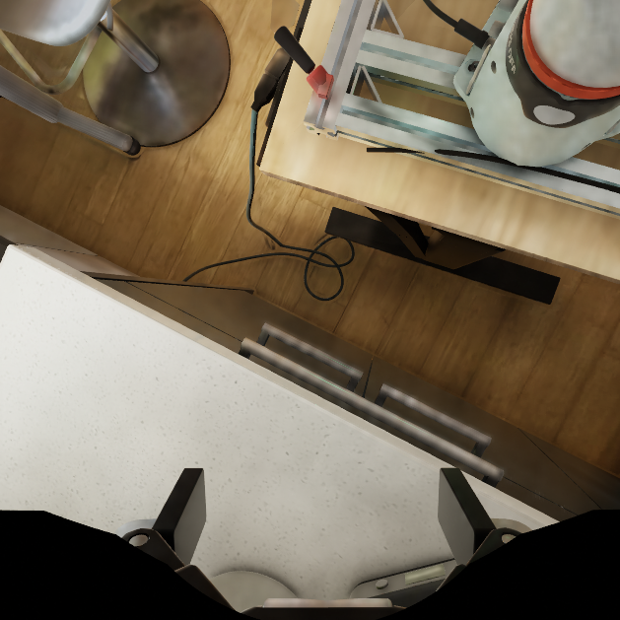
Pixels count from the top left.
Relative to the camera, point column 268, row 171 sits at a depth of 61 centimetres.
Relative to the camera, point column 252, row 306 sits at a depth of 111 centimetres.
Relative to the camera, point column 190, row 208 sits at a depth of 147 centimetres.
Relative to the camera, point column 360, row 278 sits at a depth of 139 centimetres.
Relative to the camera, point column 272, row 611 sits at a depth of 11 centimetres.
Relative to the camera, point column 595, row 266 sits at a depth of 55 centimetres.
